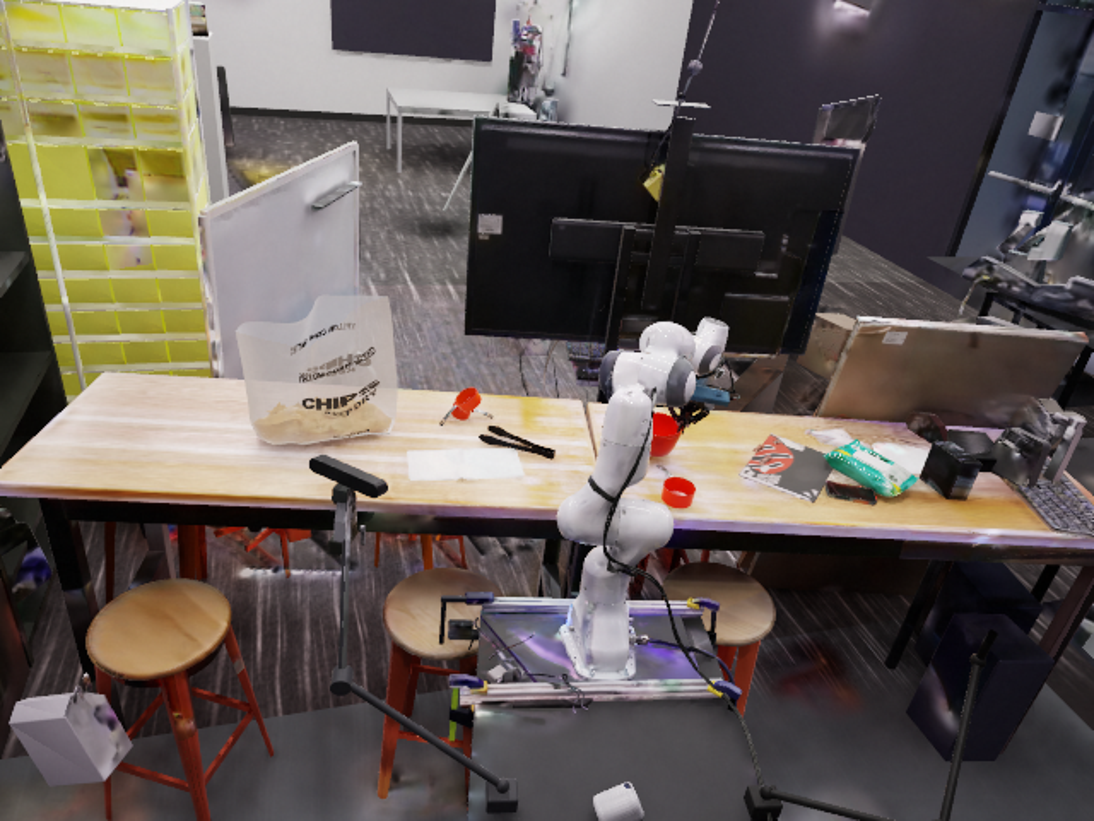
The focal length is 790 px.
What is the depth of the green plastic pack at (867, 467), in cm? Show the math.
Physical size ≈ 23.0 cm
Opposite edges: (834, 448), (905, 490)
Apparent size = √((905 − 834)² + (490 − 448)²) = 82 px
Distance from the camera = focal length × physical size ÷ apparent size = 790 × 23.0 ÷ 82 = 221.6 cm
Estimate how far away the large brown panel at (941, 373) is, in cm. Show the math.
Physical size ≈ 76.9 cm
Opposite edges: (835, 366), (1061, 382)
Apparent size = √((1061 − 835)² + (382 − 366)²) = 227 px
Distance from the camera = focal length × physical size ÷ apparent size = 790 × 76.9 ÷ 227 = 267.6 cm
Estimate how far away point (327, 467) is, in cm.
151.7
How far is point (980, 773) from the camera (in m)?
2.622
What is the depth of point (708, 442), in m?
2.434
